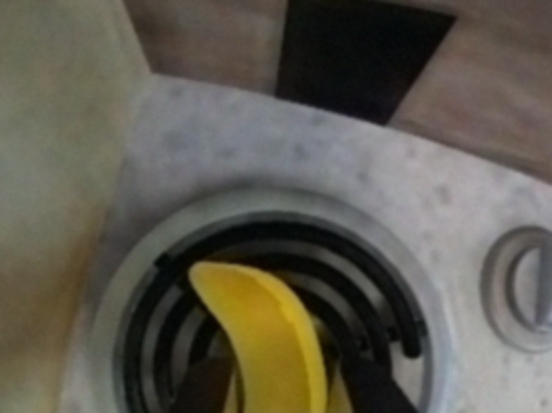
Answer this for the image: the point at (x=219, y=135) closer to the camera than the yellow banana near (x=292, y=361)?
(A) Yes
(B) No
(B)
depth from camera for the stove knob near (x=538, y=275)
(A) 0.079 m
(B) 0.037 m
(C) 0.347 m
(D) 0.165 m
(D)
How far would I have to move to get from the yellow banana near (x=292, y=361) to the stove knob near (x=538, y=275) in a straight line?
(A) 0.217 m
(B) 0.112 m
(B)
